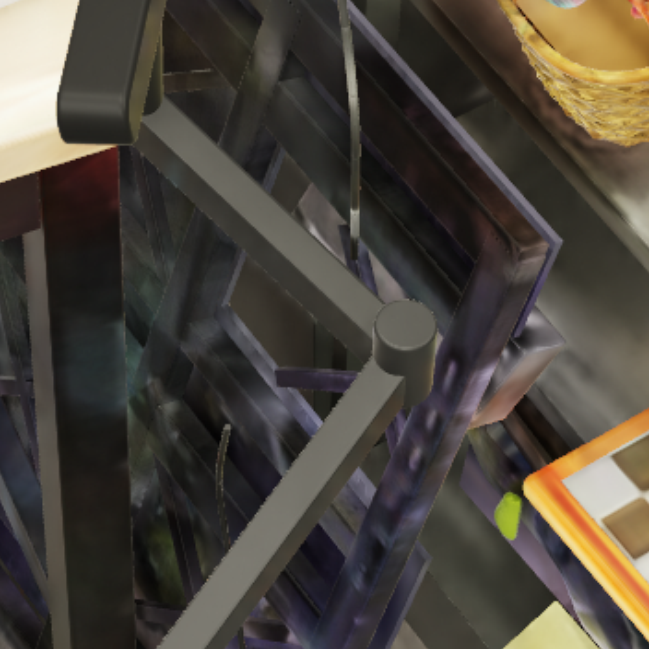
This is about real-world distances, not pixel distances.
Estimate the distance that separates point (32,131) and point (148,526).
0.78 m
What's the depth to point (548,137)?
2.41 m
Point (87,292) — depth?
2.25 m
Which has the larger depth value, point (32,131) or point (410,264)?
point (410,264)
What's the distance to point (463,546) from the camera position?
2.96 m
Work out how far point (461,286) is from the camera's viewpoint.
2.37 m
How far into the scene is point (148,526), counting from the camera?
2.82 m
